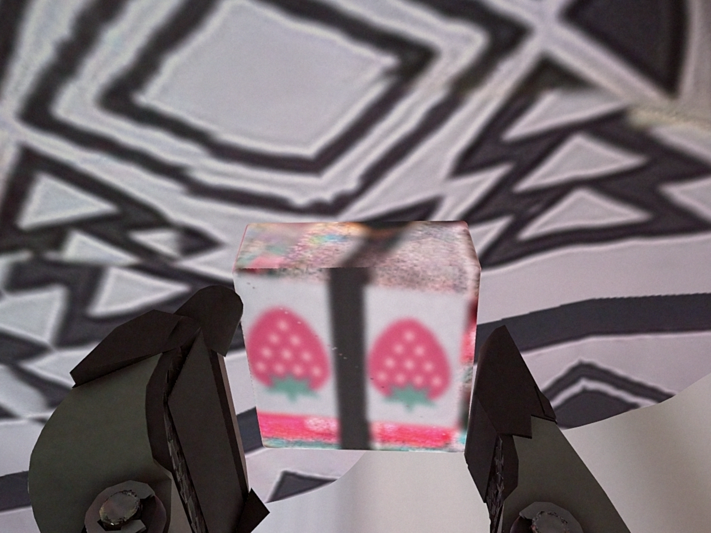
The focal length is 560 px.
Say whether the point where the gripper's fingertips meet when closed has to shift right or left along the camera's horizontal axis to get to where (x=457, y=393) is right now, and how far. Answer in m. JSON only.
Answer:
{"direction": "right", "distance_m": 0.023}

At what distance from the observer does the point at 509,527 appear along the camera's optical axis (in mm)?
83

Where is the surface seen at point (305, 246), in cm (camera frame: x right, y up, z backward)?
(-1.1, 0.4, -11.8)

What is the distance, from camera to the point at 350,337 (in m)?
0.12

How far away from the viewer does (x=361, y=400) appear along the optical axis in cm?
13.3

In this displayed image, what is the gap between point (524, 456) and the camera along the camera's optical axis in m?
0.10

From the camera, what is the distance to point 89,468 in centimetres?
8.0

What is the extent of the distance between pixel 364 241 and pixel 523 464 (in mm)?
53

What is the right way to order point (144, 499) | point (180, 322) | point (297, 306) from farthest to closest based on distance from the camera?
1. point (297, 306)
2. point (180, 322)
3. point (144, 499)

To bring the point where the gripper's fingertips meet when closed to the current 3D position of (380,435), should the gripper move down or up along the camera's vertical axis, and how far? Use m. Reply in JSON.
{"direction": "down", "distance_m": 0.022}

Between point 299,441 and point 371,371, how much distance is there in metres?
0.03

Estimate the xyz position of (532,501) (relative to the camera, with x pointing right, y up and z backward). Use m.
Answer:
(0.029, -0.038, -0.090)

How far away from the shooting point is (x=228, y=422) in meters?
0.11

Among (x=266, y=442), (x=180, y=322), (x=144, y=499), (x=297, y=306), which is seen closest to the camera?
(x=144, y=499)

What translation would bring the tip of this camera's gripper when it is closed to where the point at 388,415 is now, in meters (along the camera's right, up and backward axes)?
(0.007, -0.016, -0.005)

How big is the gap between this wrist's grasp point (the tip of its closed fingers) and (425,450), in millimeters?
34

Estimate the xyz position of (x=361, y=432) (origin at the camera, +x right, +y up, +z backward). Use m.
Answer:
(0.001, -0.042, -0.140)

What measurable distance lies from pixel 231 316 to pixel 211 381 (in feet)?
0.04

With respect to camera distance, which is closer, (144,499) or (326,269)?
(144,499)

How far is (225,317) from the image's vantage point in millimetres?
99

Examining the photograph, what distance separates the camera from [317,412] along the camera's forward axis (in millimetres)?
136

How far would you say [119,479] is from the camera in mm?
81

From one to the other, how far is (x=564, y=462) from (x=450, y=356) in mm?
35

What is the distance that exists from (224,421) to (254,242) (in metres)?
0.04

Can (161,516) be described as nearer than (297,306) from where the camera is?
Yes

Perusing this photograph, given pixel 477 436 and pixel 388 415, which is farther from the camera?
pixel 388 415

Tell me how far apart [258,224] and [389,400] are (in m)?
0.05
